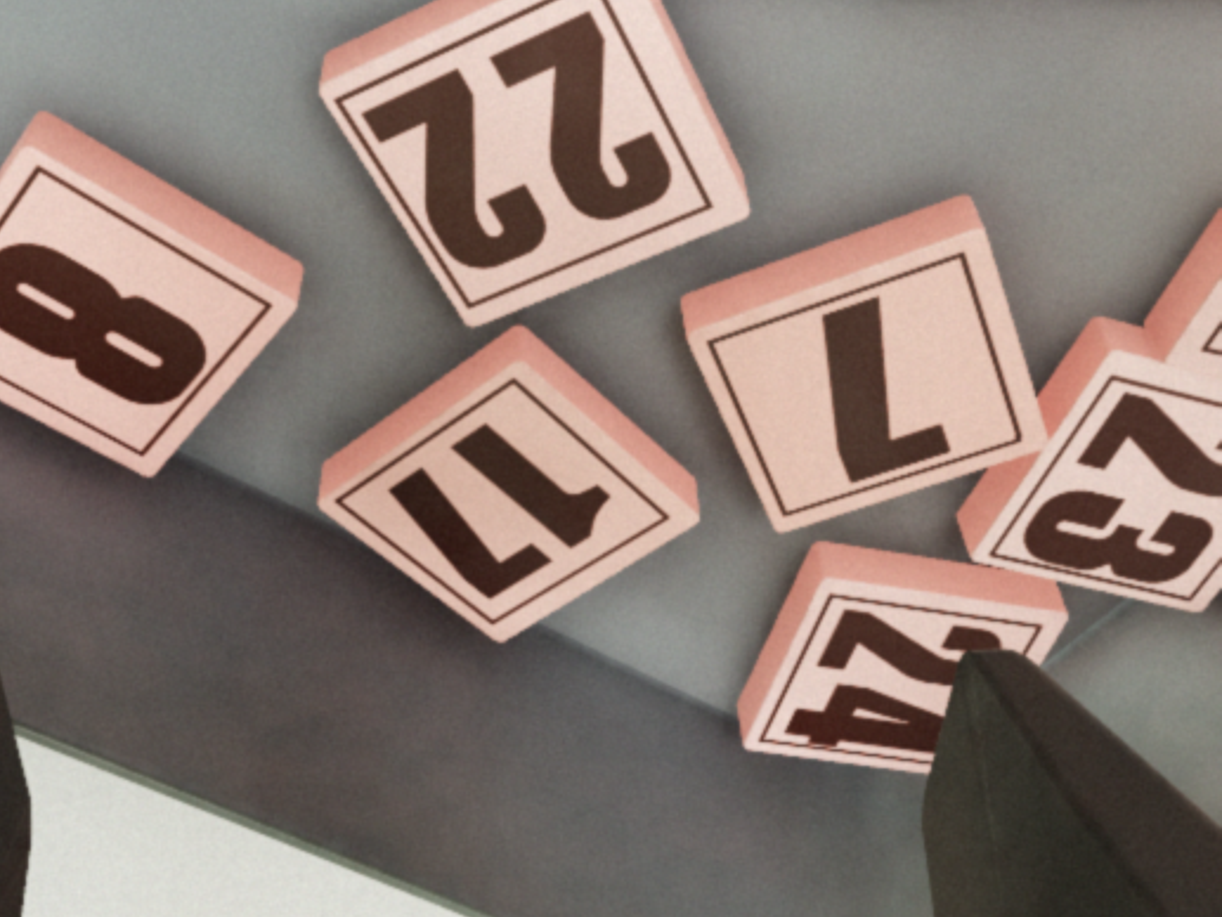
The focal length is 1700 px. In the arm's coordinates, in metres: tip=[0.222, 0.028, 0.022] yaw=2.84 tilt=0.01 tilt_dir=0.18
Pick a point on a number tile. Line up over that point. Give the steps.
Number tile: at (15, 315)
Where the gripper would land: (481, 96)
Gap right in the image ≈ -0.045 m
Gap up in the image ≈ -0.026 m
Image right, in the arm's axes = (cos(yaw), sin(yaw)) = (cos(2.84), sin(2.84)) = (-0.955, 0.297)
Image up, in the arm's axes = (-sin(yaw), cos(yaw)) = (-0.297, -0.955)
Move = gap right * image right + gap up * image up = -0.045 * (-0.955, 0.297) + (-0.026) * (-0.297, -0.955) = (0.051, 0.011) m
New position = tip + move = (0.222, 0.028) + (0.051, 0.011) = (0.273, 0.039) m
Length of the move = sqrt(0.051^2 + 0.011^2) = 0.052 m
Lined up before the move (within 0.02 m)? 0.052 >= 0.02, so no
